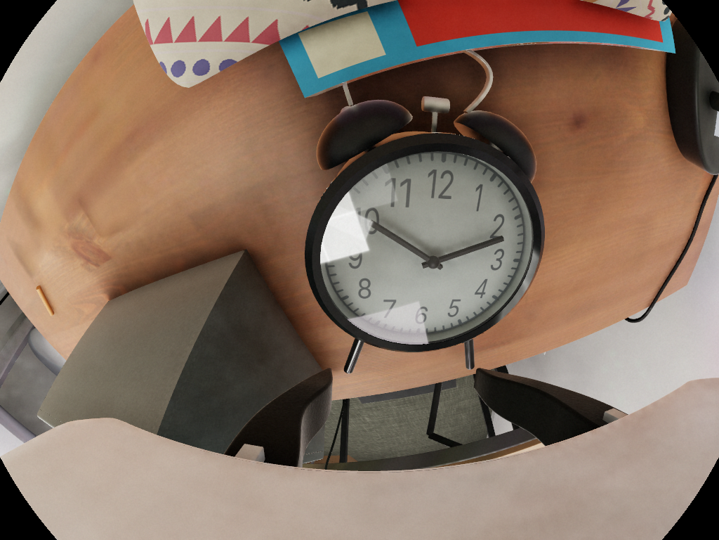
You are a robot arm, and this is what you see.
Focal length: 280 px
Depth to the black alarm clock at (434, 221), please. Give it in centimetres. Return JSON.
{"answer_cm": 9.1}
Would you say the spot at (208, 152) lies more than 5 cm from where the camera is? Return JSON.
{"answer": true}
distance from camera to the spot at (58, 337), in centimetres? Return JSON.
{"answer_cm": 24.6}
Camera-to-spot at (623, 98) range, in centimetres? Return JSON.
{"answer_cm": 8.8}
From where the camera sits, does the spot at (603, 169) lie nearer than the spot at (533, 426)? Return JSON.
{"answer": false}
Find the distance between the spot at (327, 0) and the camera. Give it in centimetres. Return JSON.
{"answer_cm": 5.2}
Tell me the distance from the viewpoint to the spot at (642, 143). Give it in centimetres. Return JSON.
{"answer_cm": 10.1}
